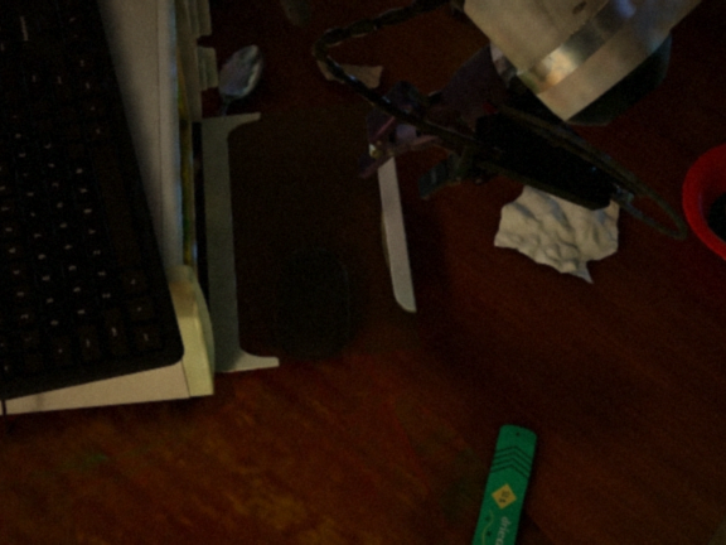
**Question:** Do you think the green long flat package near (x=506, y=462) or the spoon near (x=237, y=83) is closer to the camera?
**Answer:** Looks like the green long flat package.

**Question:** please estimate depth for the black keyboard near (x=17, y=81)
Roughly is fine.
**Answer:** About 105 cm.

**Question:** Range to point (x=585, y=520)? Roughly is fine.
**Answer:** Depth: 110 cm.

